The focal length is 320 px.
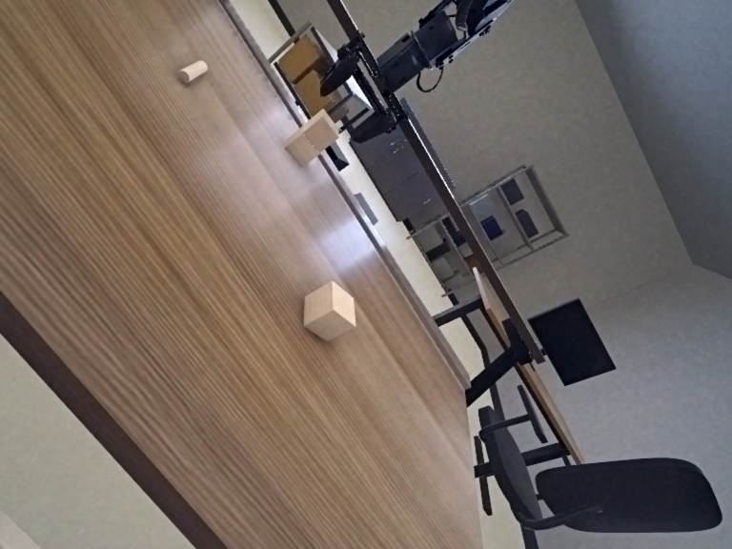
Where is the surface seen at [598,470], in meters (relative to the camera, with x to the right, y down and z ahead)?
(0.861, 0.726, 1.202)

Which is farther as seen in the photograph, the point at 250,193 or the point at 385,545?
the point at 250,193

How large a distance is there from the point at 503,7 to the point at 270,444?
1.309 feet

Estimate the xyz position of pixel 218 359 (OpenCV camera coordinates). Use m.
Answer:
(-0.076, 0.044, 0.167)

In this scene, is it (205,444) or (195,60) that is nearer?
(205,444)

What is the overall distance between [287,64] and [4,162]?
5.940ft

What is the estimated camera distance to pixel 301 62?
159.8 cm

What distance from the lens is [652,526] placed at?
129.8cm

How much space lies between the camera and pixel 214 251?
0.20 meters

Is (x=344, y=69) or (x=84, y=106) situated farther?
(x=344, y=69)

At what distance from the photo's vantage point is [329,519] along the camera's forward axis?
0.584 ft

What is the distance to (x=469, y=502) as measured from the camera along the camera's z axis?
0.34 metres

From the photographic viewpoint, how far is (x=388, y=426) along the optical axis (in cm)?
27.8

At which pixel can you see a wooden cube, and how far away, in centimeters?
[320, 139], 37.4 centimeters

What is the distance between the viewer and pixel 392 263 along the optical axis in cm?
50.5

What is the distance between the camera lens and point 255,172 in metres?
0.30

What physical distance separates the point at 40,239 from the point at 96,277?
0.074ft

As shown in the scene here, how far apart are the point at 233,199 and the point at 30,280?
0.473 ft
